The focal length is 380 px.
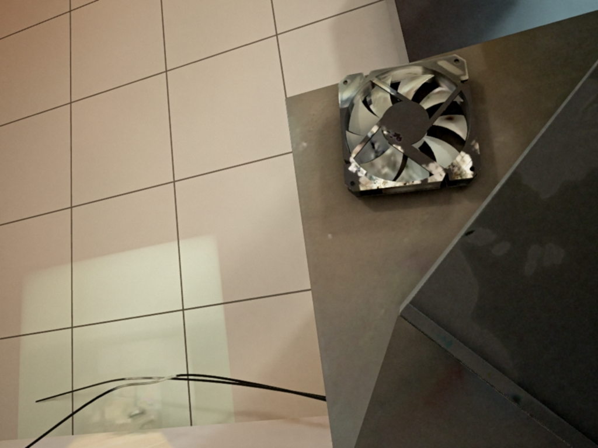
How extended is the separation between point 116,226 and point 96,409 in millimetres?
623

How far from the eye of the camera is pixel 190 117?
137.4 centimetres

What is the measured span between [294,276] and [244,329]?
0.752 ft

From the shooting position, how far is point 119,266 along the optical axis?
52.72 inches

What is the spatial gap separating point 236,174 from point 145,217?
0.372m

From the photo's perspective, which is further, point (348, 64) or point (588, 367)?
point (348, 64)

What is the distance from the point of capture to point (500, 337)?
0.725ft

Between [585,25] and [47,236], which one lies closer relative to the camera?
[585,25]

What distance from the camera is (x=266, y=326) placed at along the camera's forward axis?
115.5 cm

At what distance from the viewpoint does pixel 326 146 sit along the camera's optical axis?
39.7cm

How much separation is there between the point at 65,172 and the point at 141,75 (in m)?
0.484

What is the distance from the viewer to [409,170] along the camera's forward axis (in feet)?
1.154

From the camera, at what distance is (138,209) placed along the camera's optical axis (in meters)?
1.362

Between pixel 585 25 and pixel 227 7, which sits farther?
pixel 227 7

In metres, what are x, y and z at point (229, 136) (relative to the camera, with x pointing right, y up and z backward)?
(-0.241, 0.306, -1.314)

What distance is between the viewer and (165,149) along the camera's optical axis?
4.518ft

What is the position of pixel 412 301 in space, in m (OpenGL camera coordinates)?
(0.071, -0.049, -0.237)
